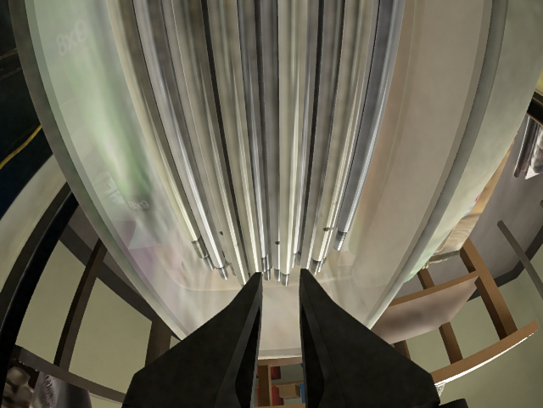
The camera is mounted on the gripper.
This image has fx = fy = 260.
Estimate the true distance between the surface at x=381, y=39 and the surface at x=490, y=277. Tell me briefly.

Roughly 0.777 m.

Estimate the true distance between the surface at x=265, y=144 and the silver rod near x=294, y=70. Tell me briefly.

Roughly 0.041 m.

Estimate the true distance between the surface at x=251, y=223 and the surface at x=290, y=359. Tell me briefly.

Roughly 0.898 m.

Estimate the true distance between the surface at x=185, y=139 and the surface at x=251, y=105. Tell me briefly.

Roughly 0.029 m.

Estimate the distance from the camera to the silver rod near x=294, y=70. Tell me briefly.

Roughly 0.068 m.

